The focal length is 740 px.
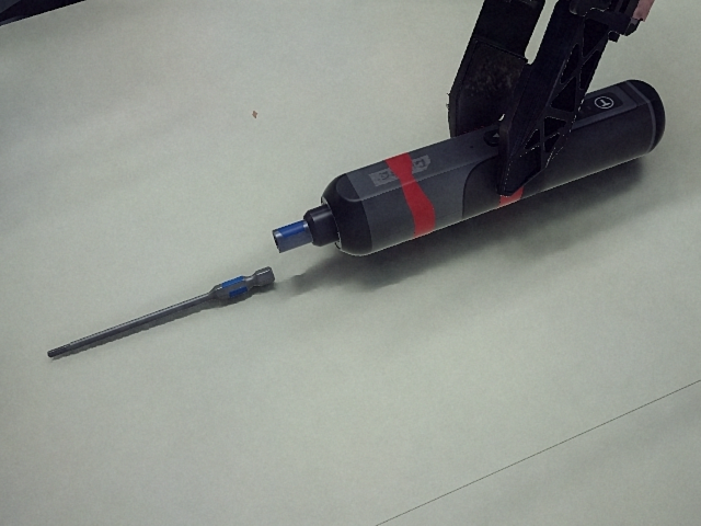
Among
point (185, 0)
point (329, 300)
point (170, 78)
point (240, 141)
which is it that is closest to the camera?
point (329, 300)

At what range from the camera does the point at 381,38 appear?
429 mm

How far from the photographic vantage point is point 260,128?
0.391 m

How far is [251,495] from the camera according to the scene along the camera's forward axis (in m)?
0.264

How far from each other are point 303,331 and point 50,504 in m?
0.115

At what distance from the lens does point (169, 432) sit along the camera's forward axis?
28.4 centimetres

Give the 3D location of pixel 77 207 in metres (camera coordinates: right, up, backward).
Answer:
(-0.137, 0.028, -0.369)

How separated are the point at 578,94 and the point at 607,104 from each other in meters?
0.046

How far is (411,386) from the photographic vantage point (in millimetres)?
285

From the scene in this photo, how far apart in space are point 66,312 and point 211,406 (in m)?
0.088

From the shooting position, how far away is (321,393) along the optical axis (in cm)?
28.7

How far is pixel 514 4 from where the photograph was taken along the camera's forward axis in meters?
0.316

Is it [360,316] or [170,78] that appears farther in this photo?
[170,78]

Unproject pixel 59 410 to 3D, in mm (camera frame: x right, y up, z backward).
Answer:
(-117, -59, -296)

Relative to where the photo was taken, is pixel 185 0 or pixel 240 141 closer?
pixel 240 141

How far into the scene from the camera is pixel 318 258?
13.01 inches

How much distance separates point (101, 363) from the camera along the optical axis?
308mm

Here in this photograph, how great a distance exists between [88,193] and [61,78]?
107 mm

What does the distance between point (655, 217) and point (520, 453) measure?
0.424 feet

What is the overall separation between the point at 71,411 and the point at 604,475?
0.668ft

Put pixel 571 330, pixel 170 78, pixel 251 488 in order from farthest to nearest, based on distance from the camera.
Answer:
1. pixel 170 78
2. pixel 571 330
3. pixel 251 488

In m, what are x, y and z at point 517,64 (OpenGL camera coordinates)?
(0.074, 0.087, -0.324)

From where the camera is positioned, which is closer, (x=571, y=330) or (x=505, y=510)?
(x=505, y=510)
